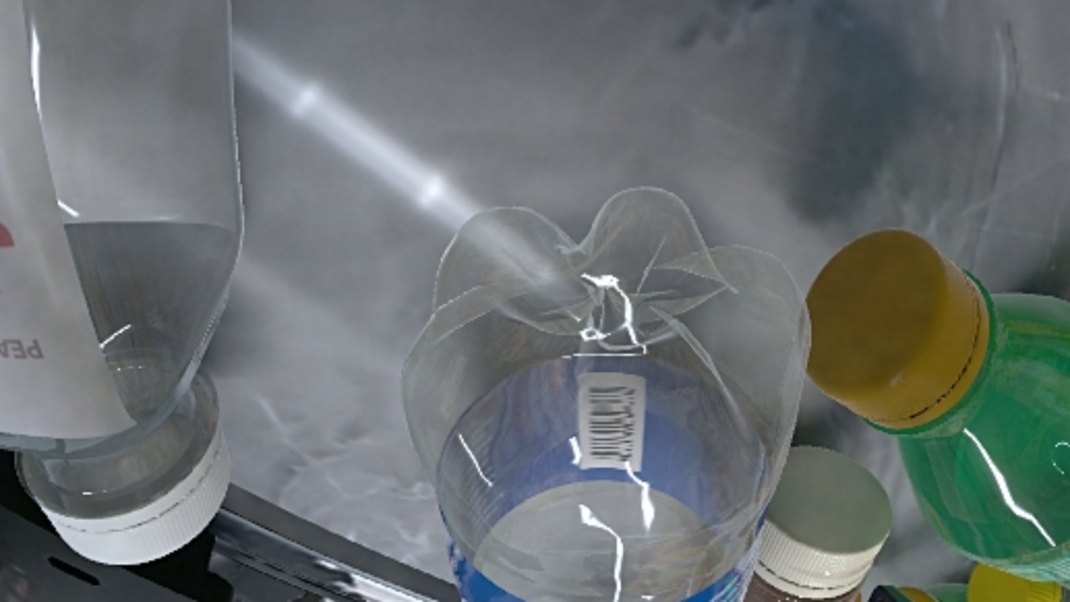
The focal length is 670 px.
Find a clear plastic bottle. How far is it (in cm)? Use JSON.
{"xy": [621, 454], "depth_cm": 7.0}
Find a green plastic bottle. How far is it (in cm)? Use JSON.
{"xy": [1037, 458], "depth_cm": 9.7}
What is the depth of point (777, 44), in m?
0.098
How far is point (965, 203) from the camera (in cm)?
12.2
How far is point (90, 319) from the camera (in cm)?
5.7
